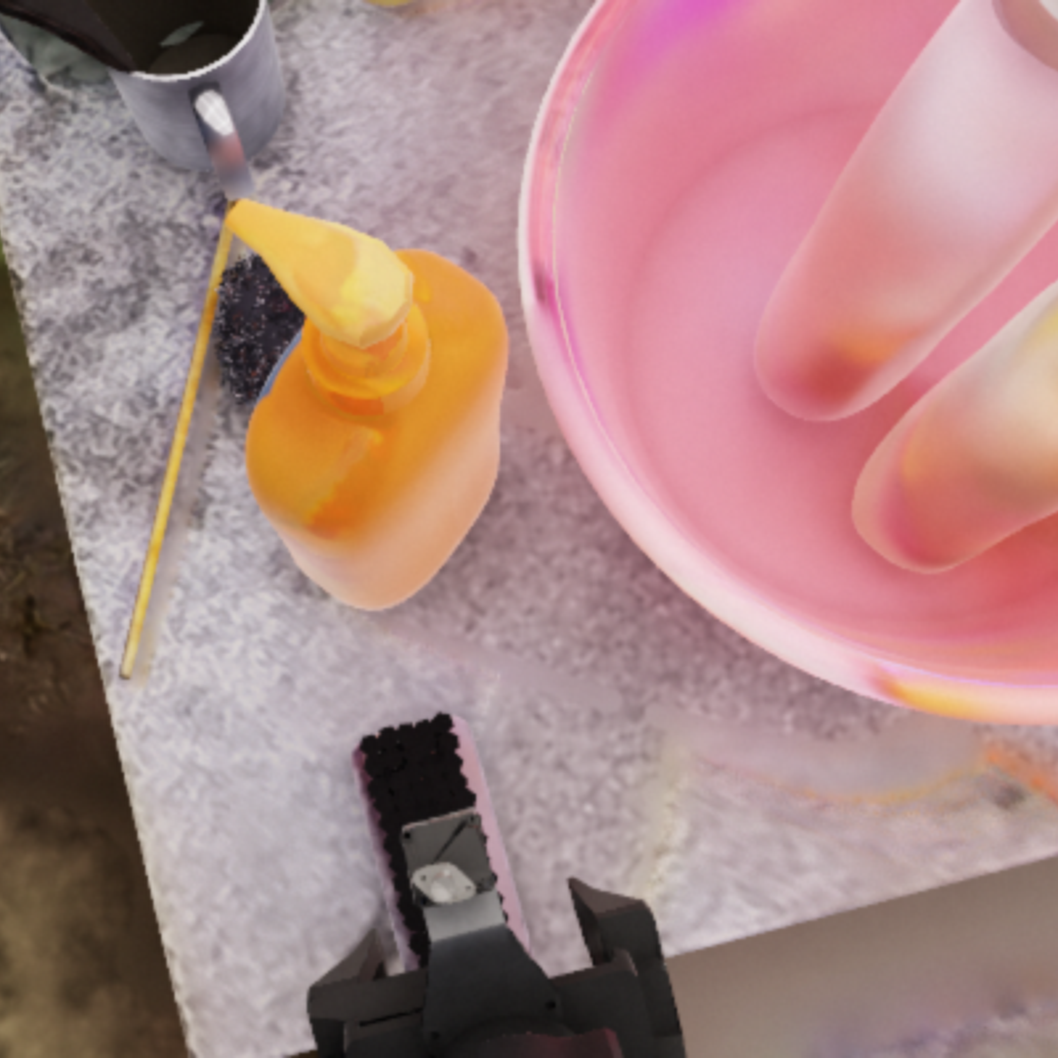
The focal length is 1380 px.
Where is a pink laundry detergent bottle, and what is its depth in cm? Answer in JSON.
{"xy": [972, 175], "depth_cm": 42.1}
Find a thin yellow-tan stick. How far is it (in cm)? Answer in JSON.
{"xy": [141, 591], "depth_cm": 61.7}
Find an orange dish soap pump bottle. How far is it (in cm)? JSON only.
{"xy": [374, 366], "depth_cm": 39.8}
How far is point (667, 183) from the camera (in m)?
0.631
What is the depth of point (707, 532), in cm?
61.4
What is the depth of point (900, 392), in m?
0.624
